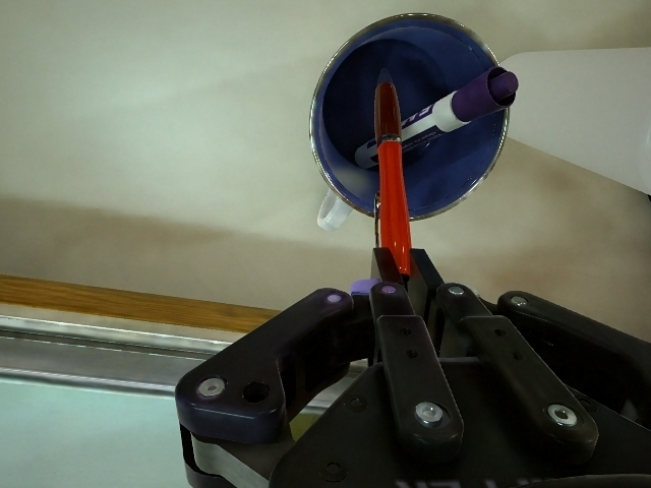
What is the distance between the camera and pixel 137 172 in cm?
28.7

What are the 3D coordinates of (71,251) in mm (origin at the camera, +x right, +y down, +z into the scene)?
(-197, 6, 313)

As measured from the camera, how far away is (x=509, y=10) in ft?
0.80

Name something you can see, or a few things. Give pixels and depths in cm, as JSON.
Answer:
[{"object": "red pen", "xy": [386, 134], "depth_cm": 19.3}, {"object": "marker", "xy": [419, 124], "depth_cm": 20.7}]

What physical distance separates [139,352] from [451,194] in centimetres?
18.8

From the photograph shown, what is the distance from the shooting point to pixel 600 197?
297mm

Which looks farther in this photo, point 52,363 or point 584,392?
point 52,363

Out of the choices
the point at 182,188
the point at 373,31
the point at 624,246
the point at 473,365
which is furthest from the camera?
the point at 624,246

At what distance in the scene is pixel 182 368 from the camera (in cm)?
21.2

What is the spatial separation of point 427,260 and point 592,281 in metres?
0.26

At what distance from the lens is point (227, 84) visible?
26.2cm

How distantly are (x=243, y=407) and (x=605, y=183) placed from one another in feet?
1.06

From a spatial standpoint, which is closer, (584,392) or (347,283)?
(584,392)

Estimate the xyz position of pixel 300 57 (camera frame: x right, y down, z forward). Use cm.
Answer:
(-1.6, -12.1, 25.5)

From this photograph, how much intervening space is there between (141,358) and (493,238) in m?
0.26

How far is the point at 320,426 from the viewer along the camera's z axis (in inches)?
3.11

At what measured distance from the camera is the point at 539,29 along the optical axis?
0.25 m

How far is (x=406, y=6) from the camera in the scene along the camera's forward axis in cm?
24.3
